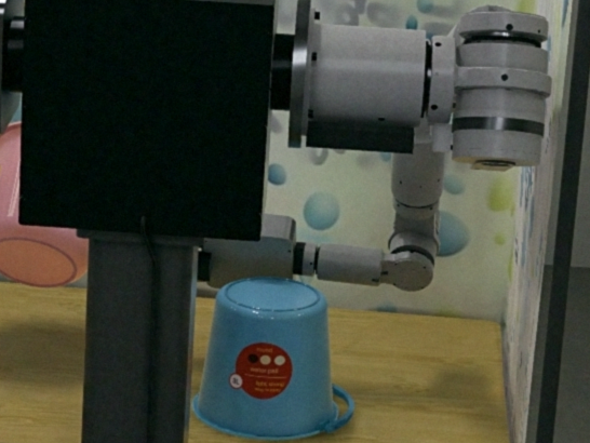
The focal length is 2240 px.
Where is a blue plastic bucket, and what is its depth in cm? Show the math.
Pixel: (272, 392)
Edges: (273, 277), (273, 439)
Size in pixels = 439 - 277 = 162 px
Actual size ~ 23.2 cm
Distance = focal length * actual size / size in pixels = 2240 * 23.2 / 162 = 320.8 cm
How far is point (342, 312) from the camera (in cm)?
348.7
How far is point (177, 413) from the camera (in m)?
2.69
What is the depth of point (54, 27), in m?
2.53
